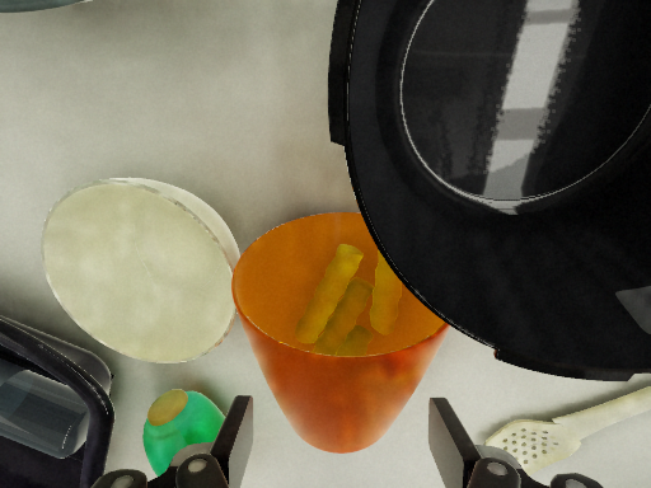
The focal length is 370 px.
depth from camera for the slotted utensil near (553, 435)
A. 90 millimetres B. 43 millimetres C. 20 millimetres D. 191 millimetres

D

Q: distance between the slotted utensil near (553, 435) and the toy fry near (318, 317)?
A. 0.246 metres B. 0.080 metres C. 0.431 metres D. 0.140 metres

D

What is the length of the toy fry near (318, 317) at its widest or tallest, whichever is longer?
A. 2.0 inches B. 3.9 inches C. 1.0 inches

A

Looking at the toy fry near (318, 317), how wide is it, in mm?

11 millimetres.

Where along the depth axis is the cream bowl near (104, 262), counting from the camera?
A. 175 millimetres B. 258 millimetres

A

